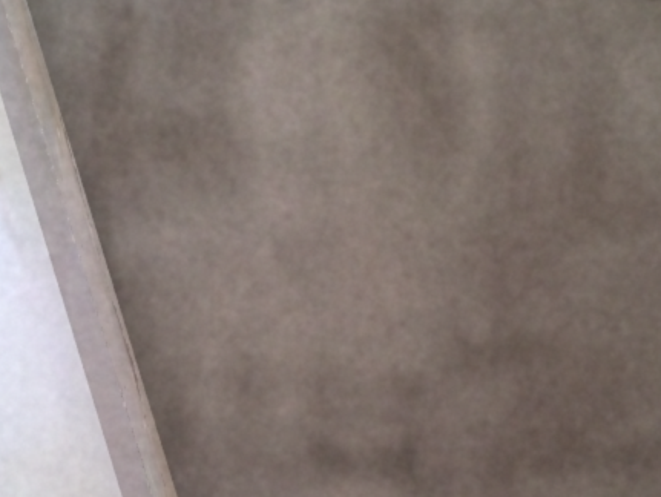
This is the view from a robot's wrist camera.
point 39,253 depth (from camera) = 0.170 metres
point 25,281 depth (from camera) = 0.169 metres
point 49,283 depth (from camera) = 0.169 metres
